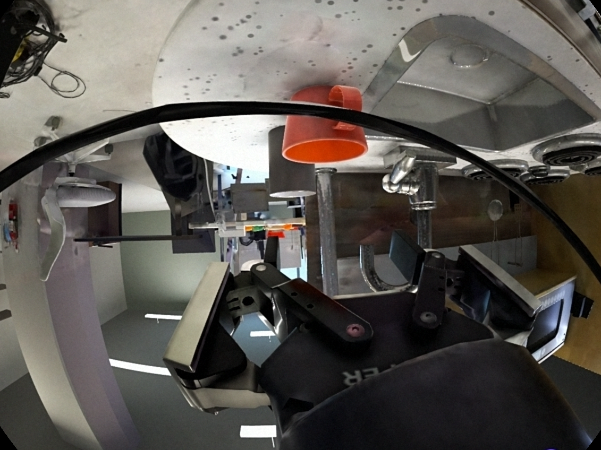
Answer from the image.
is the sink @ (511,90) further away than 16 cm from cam yes
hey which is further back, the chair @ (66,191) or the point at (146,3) the chair @ (66,191)
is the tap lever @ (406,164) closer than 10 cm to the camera no
